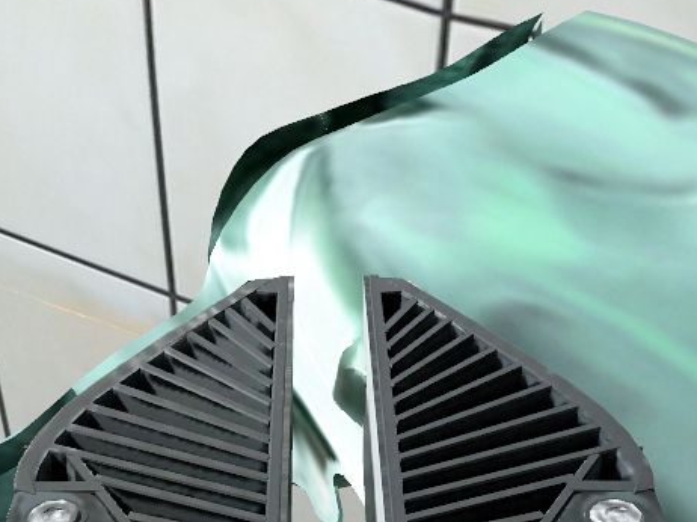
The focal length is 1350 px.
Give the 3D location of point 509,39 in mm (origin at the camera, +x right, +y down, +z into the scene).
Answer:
(28, -38, 236)

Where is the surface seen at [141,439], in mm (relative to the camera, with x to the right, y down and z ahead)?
(-20, 17, 130)

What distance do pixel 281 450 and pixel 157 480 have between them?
0.012 meters

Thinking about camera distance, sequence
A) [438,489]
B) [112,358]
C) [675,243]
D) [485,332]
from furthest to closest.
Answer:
[112,358] → [675,243] → [485,332] → [438,489]

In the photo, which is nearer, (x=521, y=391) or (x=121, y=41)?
(x=521, y=391)

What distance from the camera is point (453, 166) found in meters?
0.188

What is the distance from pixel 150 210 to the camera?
3.438 ft

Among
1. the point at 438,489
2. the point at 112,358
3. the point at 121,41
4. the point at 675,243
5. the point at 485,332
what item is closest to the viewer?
the point at 438,489

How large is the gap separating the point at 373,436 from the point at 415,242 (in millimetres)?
37

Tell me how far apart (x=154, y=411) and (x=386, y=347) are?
0.084 ft

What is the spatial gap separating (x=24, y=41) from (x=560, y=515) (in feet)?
3.080

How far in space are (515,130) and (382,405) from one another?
7.6 cm

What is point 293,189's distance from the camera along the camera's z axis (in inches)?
7.37

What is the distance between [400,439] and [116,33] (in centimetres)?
86.1

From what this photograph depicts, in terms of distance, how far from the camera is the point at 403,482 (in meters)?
0.122

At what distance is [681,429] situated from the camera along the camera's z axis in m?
0.163

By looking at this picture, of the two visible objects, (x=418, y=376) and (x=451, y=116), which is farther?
(x=451, y=116)

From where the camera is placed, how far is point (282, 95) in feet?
3.001

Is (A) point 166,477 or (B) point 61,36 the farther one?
(B) point 61,36

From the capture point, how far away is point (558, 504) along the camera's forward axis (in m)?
0.119

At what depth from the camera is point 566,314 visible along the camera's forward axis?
0.167 meters

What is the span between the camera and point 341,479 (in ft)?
0.668

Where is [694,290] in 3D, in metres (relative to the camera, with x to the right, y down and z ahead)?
(0.046, 0.004, 0.180)
